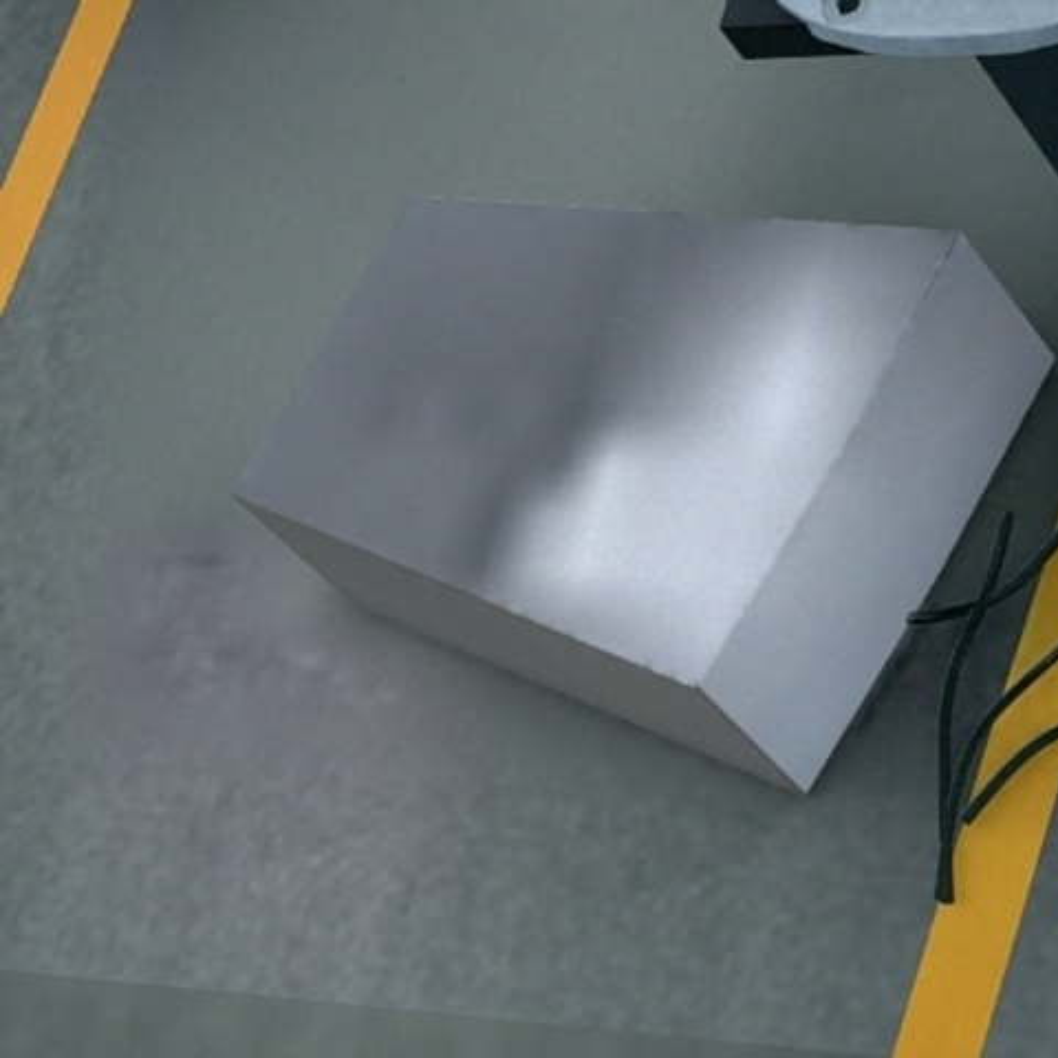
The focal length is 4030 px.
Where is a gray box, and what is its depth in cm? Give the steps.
Position in the image: (580, 519)
Opposite edges: (511, 670), (754, 218)
Apparent size = sqrt((754 - 511)**2 + (670 - 218)**2) = 513 px
Actual size ~ 27.4 cm
Depth = focal length * actual size / apparent size = 4030 * 27.4 / 513 = 215.2 cm
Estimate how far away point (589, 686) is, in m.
2.115
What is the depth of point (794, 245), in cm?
208.0
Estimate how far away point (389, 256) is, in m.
2.208
